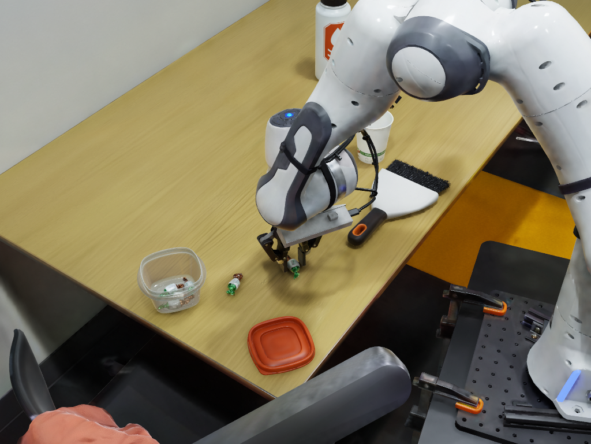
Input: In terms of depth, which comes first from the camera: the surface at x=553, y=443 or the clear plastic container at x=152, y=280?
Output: The surface at x=553, y=443
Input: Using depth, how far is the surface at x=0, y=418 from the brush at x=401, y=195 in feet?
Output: 4 ft
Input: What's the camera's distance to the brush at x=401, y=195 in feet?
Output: 5 ft
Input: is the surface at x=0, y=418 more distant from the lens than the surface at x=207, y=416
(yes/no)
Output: Yes
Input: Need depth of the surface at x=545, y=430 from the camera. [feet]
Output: 4 ft
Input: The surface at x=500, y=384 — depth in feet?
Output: 4 ft
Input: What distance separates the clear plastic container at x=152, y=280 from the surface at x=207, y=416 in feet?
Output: 1 ft
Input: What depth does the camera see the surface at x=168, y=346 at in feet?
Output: 5 ft
